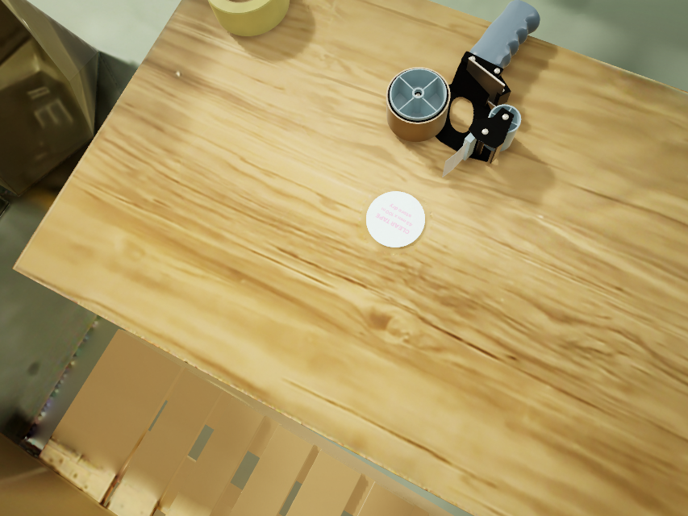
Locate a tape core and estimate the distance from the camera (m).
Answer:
(420, 133), 0.645 m

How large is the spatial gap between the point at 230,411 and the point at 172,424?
0.470 feet

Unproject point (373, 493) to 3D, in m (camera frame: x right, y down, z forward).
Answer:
(0.066, 0.528, 1.125)

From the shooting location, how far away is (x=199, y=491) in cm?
116.6

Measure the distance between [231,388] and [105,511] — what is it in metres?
0.380

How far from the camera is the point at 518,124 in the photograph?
606mm

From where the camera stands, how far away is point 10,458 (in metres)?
1.162

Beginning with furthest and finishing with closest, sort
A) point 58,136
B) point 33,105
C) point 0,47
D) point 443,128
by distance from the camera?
point 58,136 > point 33,105 > point 0,47 > point 443,128

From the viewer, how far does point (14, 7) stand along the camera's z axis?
1230 mm

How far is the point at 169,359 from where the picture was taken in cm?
124.9

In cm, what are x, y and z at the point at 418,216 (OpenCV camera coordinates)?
(9.6, -5.4, 64.7)

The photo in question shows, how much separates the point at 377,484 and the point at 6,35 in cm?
129.4

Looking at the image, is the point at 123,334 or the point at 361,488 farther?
the point at 123,334

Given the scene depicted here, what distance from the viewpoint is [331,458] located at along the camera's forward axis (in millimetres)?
1153

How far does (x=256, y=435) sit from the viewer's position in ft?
3.949

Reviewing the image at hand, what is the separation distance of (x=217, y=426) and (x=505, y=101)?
95.7 centimetres

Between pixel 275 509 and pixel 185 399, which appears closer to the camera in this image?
pixel 275 509

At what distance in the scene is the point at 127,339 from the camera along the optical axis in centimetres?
127.2
